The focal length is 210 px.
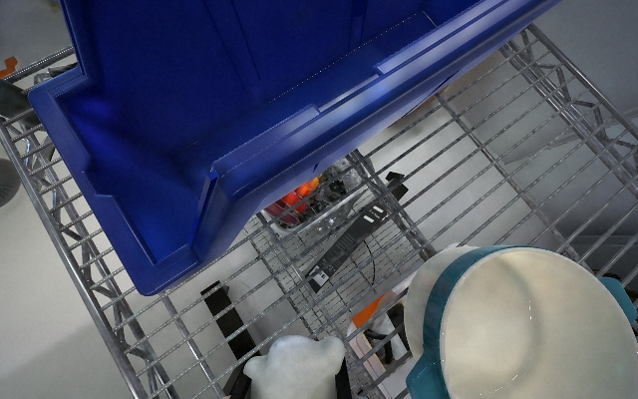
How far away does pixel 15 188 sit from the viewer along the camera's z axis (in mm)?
856

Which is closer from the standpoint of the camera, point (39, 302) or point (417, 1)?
point (417, 1)

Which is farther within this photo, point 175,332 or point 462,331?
point 175,332

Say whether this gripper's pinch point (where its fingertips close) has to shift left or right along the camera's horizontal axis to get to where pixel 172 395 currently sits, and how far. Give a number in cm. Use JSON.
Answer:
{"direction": "left", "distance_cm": 11.3}

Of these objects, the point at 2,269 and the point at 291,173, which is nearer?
the point at 291,173

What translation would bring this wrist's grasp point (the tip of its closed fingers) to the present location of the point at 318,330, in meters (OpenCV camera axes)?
(0.013, 0.001, 0.042)

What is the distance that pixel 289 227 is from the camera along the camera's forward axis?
0.68m

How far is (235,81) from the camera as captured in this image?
17.0cm

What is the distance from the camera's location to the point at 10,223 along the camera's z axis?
0.83 metres

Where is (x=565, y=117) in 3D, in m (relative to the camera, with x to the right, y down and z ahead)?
(0.273, -0.091, 0.227)

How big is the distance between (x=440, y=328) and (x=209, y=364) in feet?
3.24

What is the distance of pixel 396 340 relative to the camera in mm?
491

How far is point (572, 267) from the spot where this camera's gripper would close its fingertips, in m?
0.19

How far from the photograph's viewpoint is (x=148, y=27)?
4.50 inches

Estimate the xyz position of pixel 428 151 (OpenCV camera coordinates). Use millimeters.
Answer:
(528, -234, 994)

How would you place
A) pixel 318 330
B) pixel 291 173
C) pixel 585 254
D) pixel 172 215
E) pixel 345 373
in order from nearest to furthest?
pixel 291 173 < pixel 345 373 < pixel 172 215 < pixel 318 330 < pixel 585 254

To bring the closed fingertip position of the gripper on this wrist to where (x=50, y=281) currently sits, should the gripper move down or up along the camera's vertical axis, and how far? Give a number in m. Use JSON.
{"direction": "down", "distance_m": 0.211}

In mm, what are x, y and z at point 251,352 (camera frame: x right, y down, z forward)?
(-55, 125, 168)

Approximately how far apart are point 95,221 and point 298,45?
1.15m

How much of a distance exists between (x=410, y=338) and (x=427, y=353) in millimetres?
31

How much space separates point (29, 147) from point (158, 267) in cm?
24.6

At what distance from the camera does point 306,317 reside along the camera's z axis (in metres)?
0.83

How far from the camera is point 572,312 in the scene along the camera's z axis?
153mm

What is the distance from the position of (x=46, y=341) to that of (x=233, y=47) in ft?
4.28

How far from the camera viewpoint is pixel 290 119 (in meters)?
0.06

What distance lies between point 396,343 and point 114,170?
23.62 inches

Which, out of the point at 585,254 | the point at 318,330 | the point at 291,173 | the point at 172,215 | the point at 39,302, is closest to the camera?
the point at 291,173
